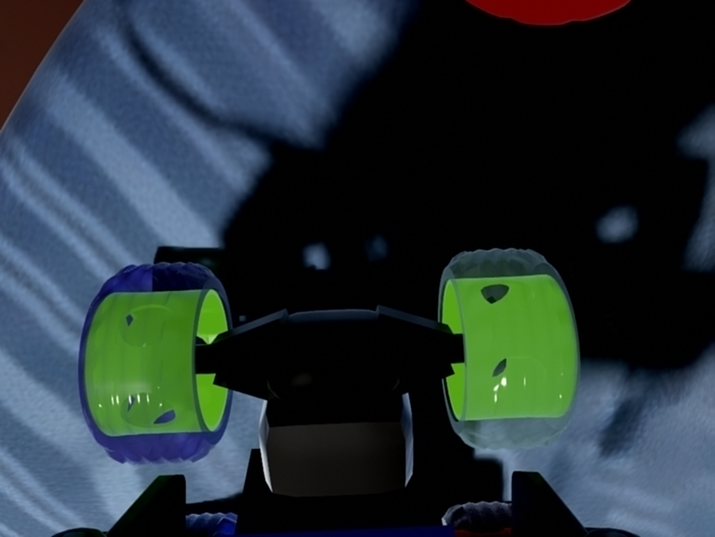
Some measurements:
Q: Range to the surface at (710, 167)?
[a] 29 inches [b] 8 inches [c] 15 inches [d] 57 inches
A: b
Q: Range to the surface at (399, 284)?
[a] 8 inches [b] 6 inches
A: a
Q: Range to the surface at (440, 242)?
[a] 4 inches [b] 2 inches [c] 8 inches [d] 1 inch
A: c
